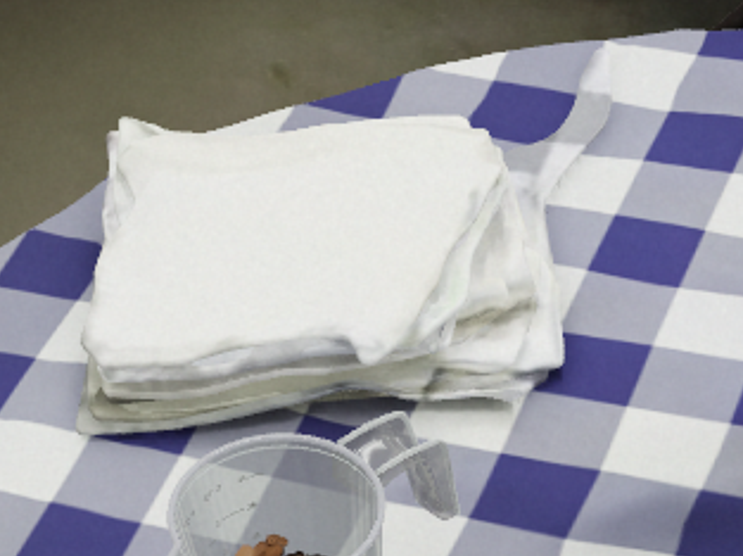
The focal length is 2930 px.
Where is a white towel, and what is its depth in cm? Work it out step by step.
Position in the image: (245, 298)
Opposite edges: (104, 249), (471, 257)
Span in pixels = sqrt((471 - 104)^2 + (257 - 249)^2) = 367 px
True span: about 16.8 cm
Depth = focal length * true span / span in pixels = 2930 * 16.8 / 367 = 134.1 cm
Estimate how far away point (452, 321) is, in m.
1.251
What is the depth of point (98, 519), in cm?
124.5
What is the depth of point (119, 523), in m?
1.241
